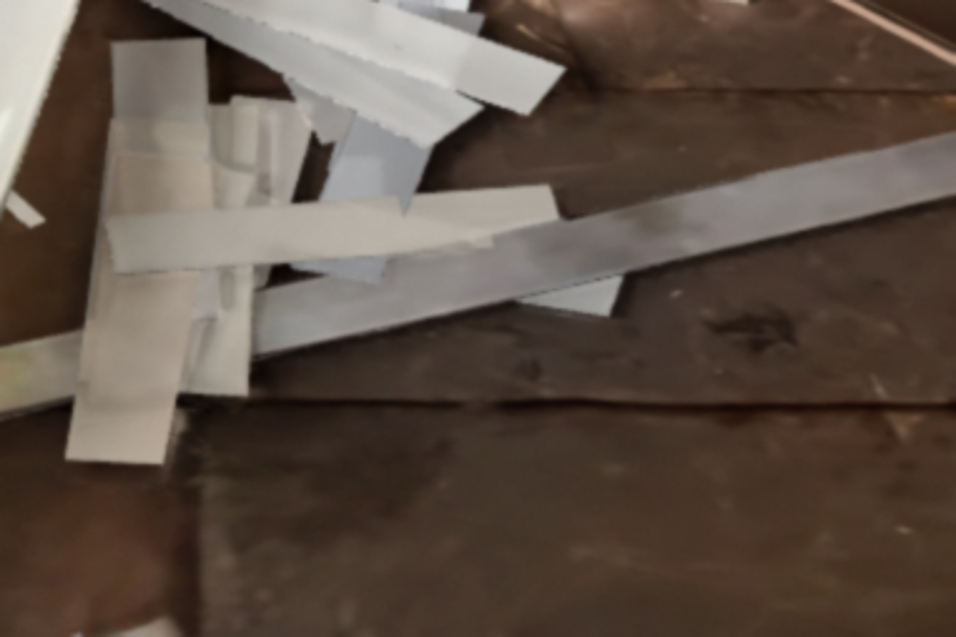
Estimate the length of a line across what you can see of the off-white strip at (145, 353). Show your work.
Actual span ≈ 2.5 cm
Edge pixels: (85, 343), (182, 360)
Apparent span = √((182 − 85)² + (360 − 343)²) = 98 px
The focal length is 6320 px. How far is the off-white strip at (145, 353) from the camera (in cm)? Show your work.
Distance = focal length × actual span / apparent span = 6320 × 2.5 / 98 = 161.2 cm
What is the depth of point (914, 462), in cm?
153.8
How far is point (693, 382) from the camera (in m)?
1.563
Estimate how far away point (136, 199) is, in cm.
161.5
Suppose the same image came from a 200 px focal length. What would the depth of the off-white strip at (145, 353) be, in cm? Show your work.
Distance = focal length × actual span / apparent span = 200 × 2.5 / 98 = 5.1 cm
